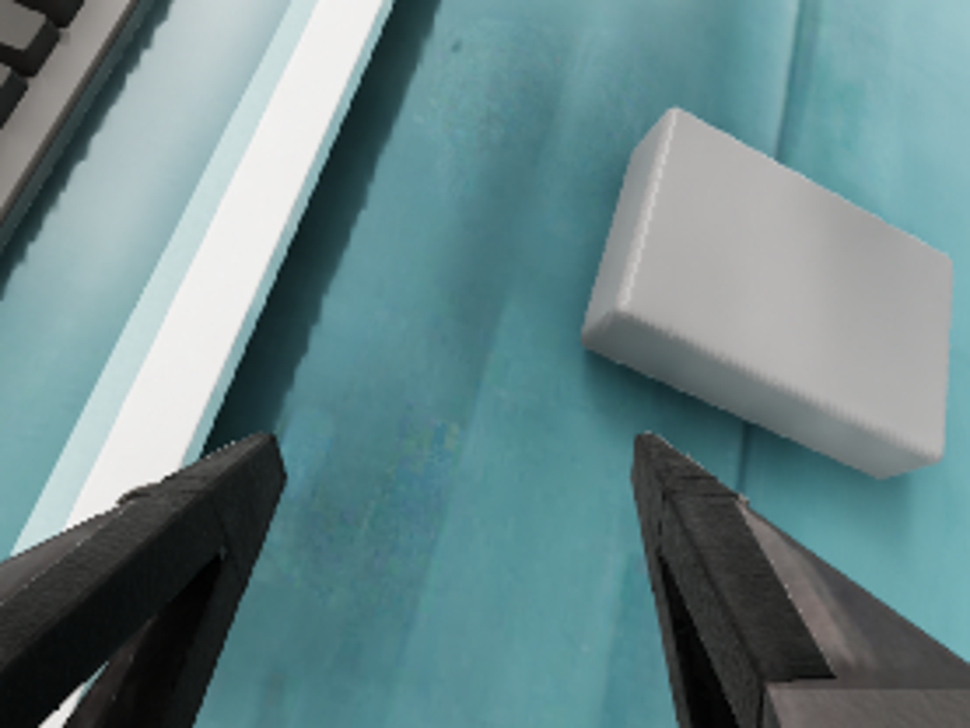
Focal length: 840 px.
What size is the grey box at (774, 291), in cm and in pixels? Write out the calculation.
True span ≈ 13.2 cm
Edges: (612, 219), (948, 369)
Span in pixels = √((948 − 612)² + (369 − 219)²) = 368 px
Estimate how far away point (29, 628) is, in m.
0.09
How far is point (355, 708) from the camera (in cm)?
21.9
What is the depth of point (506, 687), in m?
0.24
